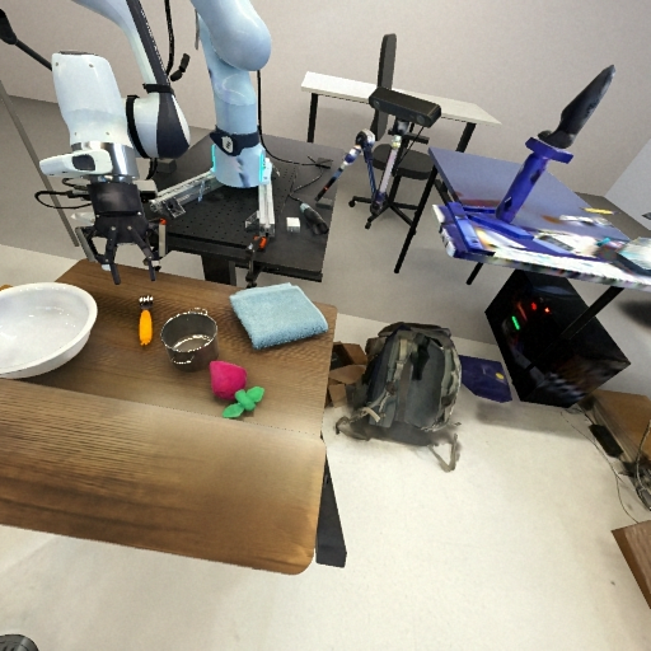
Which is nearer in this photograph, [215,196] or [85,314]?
[85,314]

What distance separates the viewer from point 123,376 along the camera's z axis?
1.824ft

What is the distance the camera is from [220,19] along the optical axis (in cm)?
65.3

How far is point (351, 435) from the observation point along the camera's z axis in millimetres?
1276

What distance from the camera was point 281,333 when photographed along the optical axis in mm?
643

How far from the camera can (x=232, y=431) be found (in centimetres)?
38.5

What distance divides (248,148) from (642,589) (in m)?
1.900

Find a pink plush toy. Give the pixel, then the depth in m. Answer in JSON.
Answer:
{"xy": [225, 374], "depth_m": 0.542}

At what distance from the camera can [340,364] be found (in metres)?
1.337

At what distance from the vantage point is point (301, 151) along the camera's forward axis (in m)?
1.387

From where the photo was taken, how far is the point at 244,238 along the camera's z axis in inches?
32.79

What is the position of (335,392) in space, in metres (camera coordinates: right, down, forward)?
(0.040, 0.283, 1.321)

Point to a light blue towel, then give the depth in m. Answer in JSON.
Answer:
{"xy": [287, 308], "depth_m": 0.699}

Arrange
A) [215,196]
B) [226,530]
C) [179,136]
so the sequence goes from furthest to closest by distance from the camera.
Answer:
[215,196], [179,136], [226,530]

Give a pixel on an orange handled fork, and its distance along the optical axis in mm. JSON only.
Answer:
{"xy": [146, 336], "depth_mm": 599}

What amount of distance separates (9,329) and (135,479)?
1.534 ft

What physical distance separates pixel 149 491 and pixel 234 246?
621 millimetres

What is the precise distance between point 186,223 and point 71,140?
14.07 inches

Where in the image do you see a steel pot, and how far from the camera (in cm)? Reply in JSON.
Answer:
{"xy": [186, 355], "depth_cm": 54.4}

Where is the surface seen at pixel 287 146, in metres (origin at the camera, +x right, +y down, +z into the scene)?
(-0.169, -0.805, 1.406)
